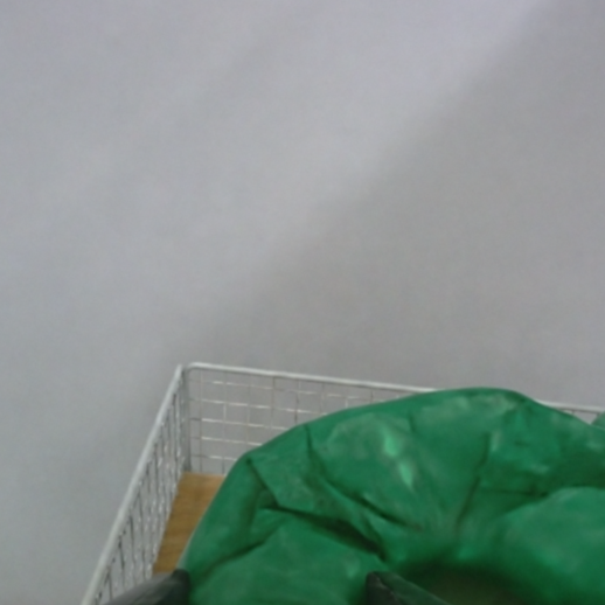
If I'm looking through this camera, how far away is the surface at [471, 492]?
It's about 4.6 inches away.
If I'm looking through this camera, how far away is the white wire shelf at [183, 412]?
It's about 12.6 inches away.
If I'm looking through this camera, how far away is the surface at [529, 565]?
It's about 4.2 inches away.
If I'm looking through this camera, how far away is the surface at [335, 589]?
It's about 3.9 inches away.
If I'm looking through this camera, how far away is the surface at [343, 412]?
It's about 5.0 inches away.
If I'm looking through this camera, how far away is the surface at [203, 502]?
It's about 12.1 inches away.
